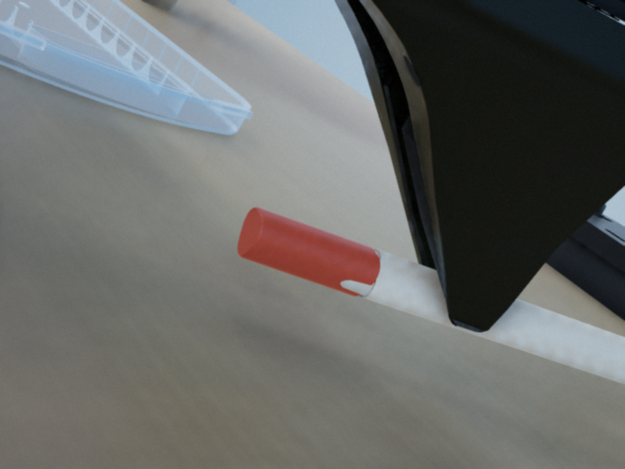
The estimated depth of the spot at pixel (292, 348) from the camera is 9.3 inches.
Relative to the camera, the red cap at (351, 261) sits at a depth of 9.7 inches.
In camera coordinates, the spot at pixel (583, 117) has a depth of 8.6 inches.
The camera depth at the spot at pixel (137, 389) is 7.1 inches.
Taking depth into account, the spot at pixel (292, 348) and the red cap at (351, 261) are 1.0 inches apart.
The spot at pixel (447, 103) appears at a camera distance of 8.4 inches.
Looking through the camera, the spot at pixel (481, 65) is about 8.1 inches away.
